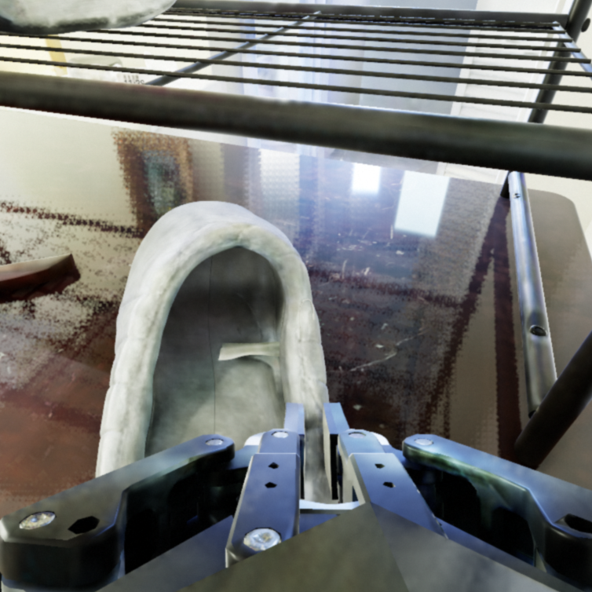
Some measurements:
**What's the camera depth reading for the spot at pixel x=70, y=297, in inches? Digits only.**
11.4

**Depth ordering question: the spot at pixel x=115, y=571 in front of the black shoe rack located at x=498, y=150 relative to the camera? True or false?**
true

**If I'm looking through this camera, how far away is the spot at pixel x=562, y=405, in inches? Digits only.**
6.7

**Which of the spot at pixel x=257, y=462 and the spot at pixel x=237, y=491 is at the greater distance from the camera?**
spot at pixel x=237, y=491

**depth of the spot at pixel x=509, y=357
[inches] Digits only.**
9.9

